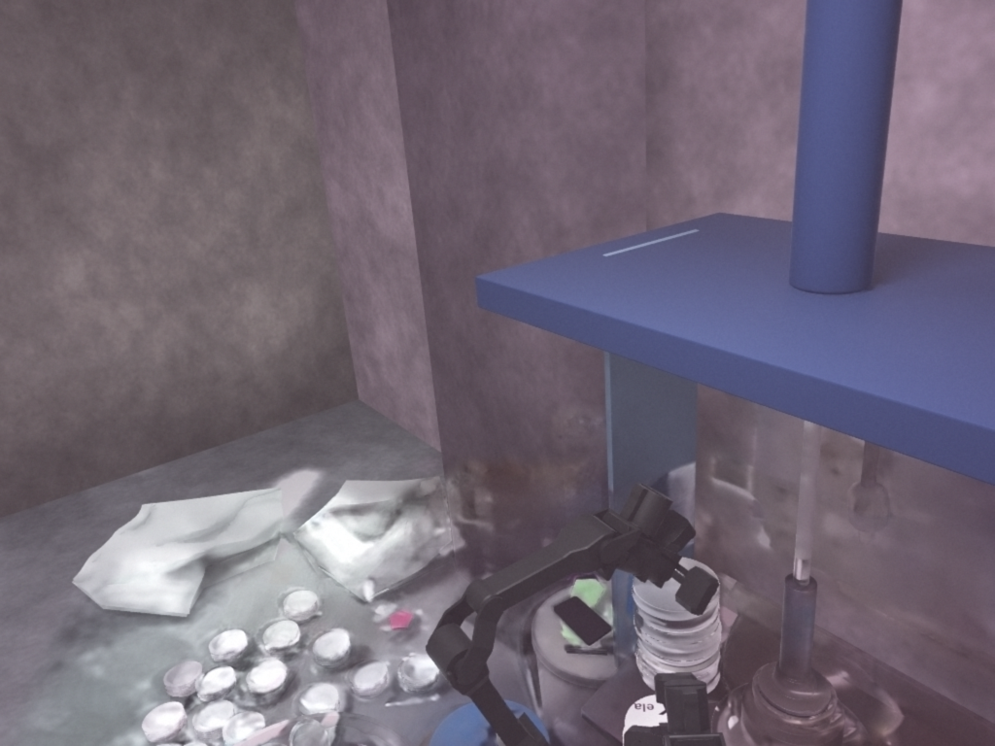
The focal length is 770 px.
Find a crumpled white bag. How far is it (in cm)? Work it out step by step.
Position in the image: (169, 551)
Endpoints: (172, 501), (186, 615)
Size in pixels = sqrt((186 - 172)^2 + (615 - 501)^2) = 115 px
Physical size: about 42.4 cm
Depth = focal length * physical size / size in pixels = 770 * 42.4 / 115 = 283.9 cm
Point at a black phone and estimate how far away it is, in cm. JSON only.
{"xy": [571, 615], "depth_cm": 188.2}
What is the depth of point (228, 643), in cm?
246.7
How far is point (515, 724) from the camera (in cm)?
110.7
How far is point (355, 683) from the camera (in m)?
2.237
